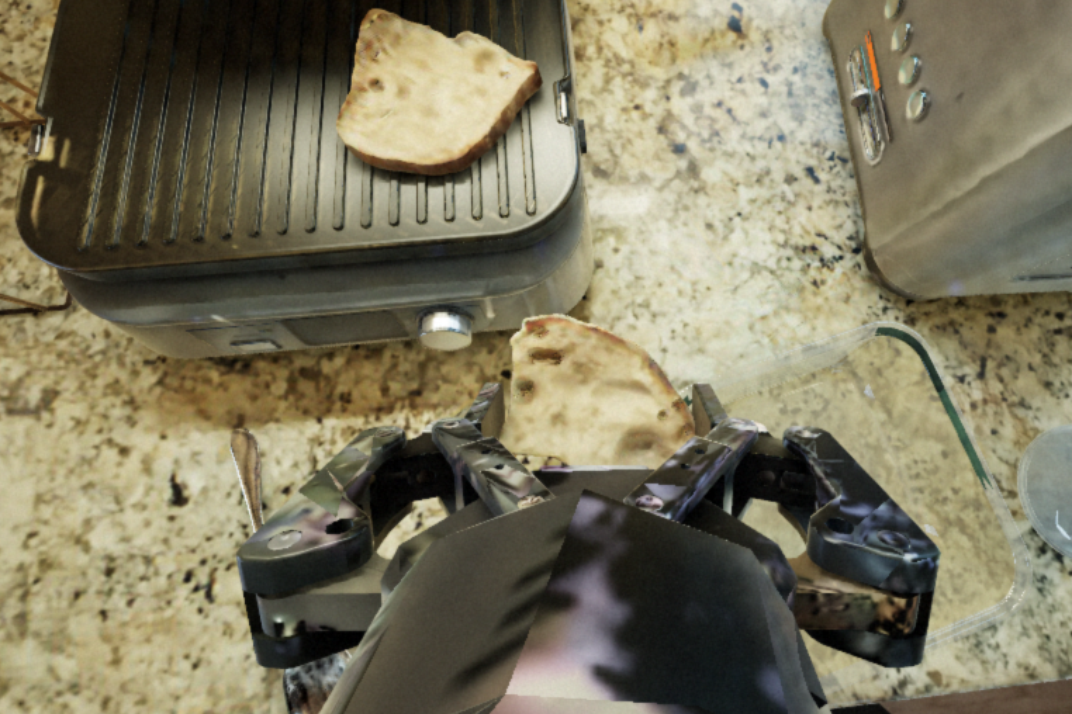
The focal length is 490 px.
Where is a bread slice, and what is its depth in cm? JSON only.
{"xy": [408, 70], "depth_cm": 26.2}
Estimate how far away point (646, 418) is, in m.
0.192
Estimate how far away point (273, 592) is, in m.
0.096
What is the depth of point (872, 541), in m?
0.099
